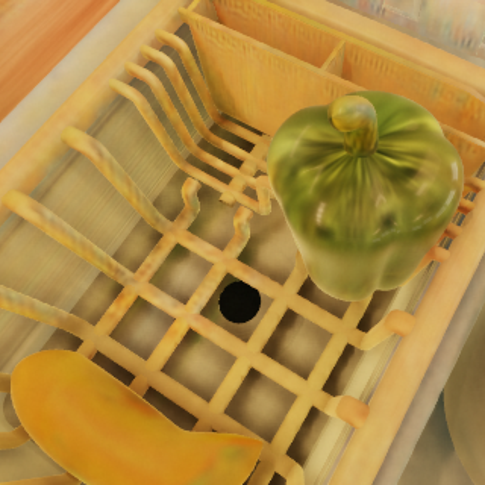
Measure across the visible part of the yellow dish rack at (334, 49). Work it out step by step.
Real span ≈ 13.0 cm
Edges: (47, 120), (451, 317)
Span in pixels = √((451 - 47)² + (317 - 120)²) = 449 px
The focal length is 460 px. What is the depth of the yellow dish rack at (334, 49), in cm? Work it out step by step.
Distance from the camera = focal length · real span / span in pixels = 460 · 13.0 / 449 = 13.3 cm
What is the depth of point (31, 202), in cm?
13.0
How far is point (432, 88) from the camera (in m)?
0.144
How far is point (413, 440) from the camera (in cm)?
11.3
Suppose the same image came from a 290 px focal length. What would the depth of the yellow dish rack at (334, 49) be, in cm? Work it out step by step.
Distance from the camera = focal length · real span / span in pixels = 290 · 13.0 / 449 = 8.4 cm
